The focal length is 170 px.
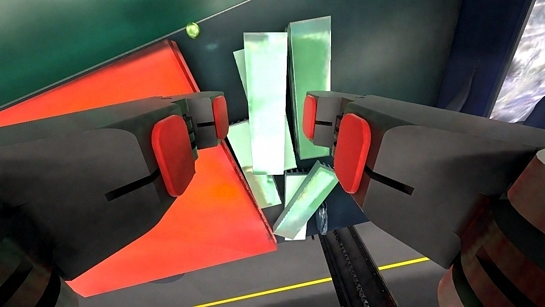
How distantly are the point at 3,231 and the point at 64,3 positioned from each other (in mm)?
302

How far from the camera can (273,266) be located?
1.688 m

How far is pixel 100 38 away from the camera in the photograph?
203 millimetres

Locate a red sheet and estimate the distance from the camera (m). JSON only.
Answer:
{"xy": [244, 179], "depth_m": 0.293}

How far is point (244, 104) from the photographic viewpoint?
0.241m

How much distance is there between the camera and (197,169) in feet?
0.852

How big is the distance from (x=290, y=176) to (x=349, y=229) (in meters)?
0.472

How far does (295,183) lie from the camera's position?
28.3 cm

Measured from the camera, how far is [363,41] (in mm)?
210

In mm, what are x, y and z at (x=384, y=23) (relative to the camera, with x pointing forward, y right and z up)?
(203, 137, 158)

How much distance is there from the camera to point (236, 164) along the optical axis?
0.278 metres

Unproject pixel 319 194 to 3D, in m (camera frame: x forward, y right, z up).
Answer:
(0.272, 0.076, -0.067)

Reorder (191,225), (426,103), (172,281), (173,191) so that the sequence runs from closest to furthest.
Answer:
(173,191) < (426,103) < (191,225) < (172,281)

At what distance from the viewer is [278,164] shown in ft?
0.733

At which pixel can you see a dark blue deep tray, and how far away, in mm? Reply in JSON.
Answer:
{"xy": [486, 18], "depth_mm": 175}

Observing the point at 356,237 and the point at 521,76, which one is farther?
the point at 356,237

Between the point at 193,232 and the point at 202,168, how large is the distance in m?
0.148

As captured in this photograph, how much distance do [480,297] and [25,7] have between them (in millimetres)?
405

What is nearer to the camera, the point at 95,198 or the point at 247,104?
the point at 95,198
